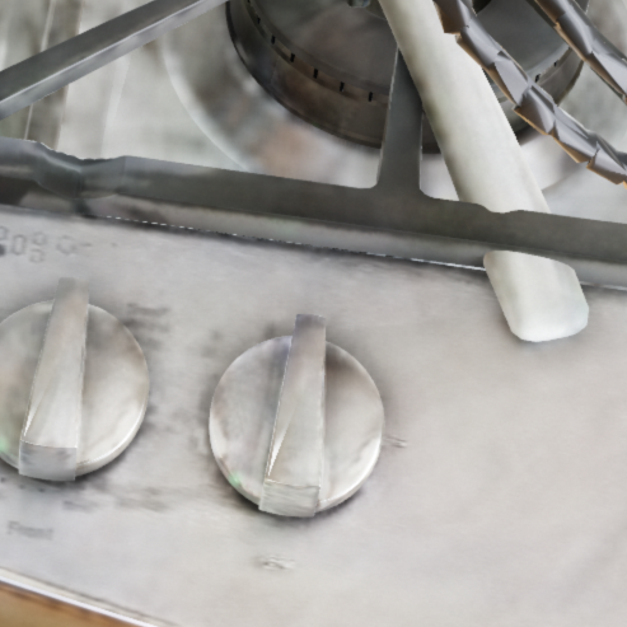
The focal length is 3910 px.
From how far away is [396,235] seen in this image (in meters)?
1.158

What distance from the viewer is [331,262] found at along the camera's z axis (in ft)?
3.805

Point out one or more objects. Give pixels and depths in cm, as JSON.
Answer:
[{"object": "range knob", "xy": [70, 360], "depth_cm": 111.0}]

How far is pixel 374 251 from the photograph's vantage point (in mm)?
1163

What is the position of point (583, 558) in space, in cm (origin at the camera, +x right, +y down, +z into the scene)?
(7.8, 7.1, 113.4)

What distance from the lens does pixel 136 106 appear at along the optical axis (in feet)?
4.186

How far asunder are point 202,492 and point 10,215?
0.336ft

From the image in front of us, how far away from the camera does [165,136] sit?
1.269m

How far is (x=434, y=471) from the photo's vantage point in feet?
3.740

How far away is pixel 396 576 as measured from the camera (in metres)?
1.128

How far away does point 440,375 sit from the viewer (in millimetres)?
1150

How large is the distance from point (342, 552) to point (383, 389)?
0.051 m

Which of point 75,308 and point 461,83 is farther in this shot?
point 461,83

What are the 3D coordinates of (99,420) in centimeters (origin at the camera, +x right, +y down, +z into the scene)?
(-6.1, 3.1, 112.4)

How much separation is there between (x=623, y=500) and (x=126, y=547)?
0.146 metres

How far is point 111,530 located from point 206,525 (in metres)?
0.028
